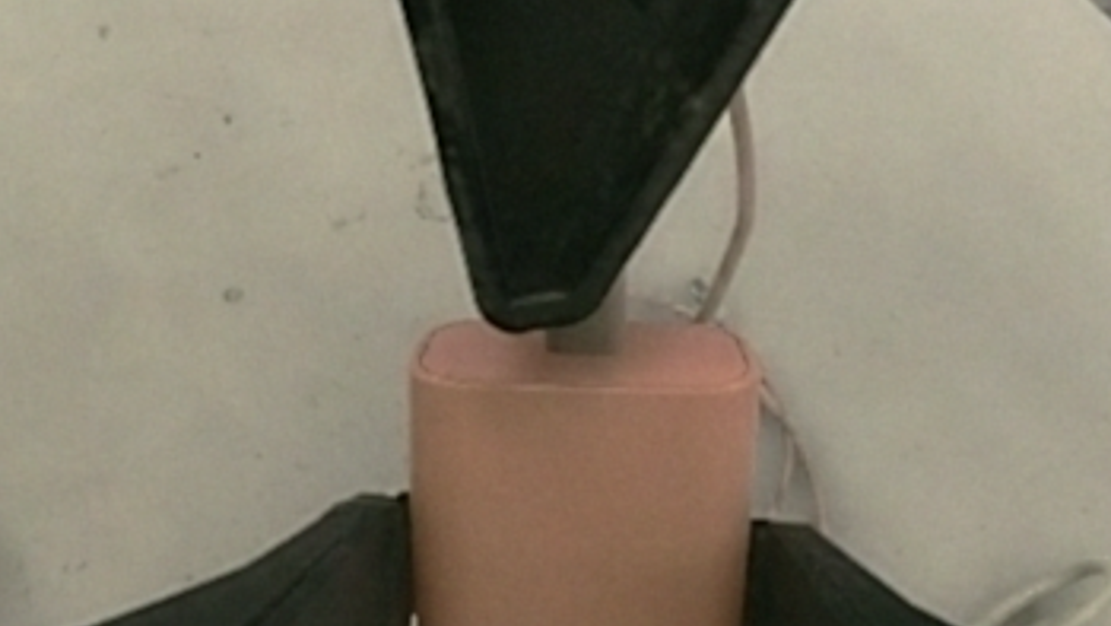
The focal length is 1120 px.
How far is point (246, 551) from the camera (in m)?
0.31
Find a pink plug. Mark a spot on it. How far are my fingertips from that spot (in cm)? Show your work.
Where the fingertips would meet: at (581, 502), depth ~ 13.9 cm
Pink plug: at (592, 570), depth ~ 12.9 cm
Forward = object depth - fingertip depth = 12.9 - 13.9 = -1.0 cm
Right of the fingertips ~ 0.1 cm
Down from the fingertips ~ 0.6 cm
Distance = sqrt(forward**2 + right**2 + down**2) = sqrt((-1.0)**2 + 0.1**2 + 0.6**2) = 1.2 cm
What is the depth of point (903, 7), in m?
0.51
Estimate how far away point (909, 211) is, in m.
0.44
